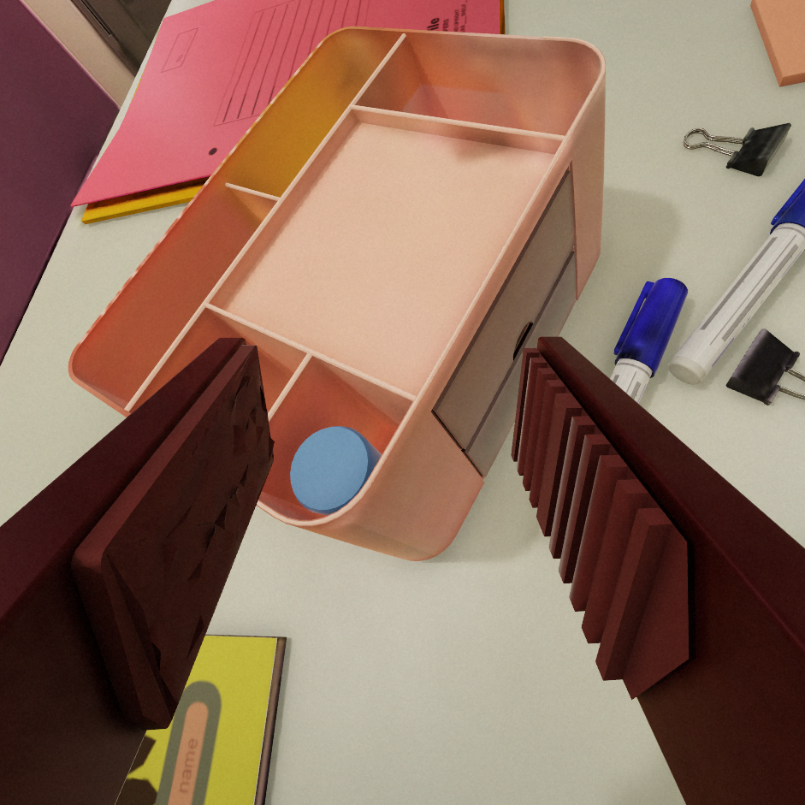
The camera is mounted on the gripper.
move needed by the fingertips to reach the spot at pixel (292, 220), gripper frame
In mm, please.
left 39 mm, up 15 mm, forward 131 mm
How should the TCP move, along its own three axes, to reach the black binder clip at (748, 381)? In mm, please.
right 143 mm, down 45 mm, forward 93 mm
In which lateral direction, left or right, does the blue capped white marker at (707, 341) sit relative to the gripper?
right
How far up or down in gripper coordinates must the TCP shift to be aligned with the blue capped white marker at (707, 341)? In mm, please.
down 31 mm
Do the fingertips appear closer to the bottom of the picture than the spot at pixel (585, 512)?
no
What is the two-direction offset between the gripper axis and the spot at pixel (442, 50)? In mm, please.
right 25 mm, up 79 mm
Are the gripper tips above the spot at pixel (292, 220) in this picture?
no
